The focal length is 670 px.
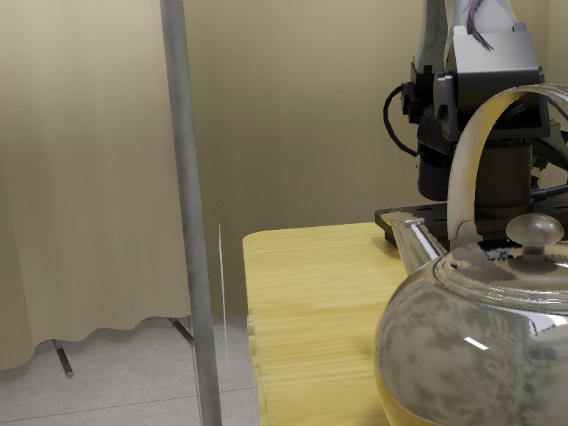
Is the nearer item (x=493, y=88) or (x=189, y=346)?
(x=493, y=88)

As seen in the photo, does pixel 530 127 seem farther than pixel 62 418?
No

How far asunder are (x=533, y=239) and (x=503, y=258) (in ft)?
0.047

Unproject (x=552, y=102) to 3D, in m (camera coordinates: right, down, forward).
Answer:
(0.232, -0.095, 0.582)

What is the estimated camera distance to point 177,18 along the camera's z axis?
68.3 cm

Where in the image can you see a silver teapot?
(507,405)

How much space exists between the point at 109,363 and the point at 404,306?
192.9 centimetres

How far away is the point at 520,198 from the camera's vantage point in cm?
56.6

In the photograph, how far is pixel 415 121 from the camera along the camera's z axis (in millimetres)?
867

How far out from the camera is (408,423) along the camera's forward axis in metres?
0.253

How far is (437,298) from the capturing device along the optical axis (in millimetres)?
257

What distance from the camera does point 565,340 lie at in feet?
0.736

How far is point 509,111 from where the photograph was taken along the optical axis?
0.559 m

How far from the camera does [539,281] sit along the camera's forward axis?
0.800 feet

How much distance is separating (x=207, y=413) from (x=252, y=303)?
363 mm

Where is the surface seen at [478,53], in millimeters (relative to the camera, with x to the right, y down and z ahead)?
(164, -135, 570)

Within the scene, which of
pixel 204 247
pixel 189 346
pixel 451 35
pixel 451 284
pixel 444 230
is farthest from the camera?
pixel 189 346
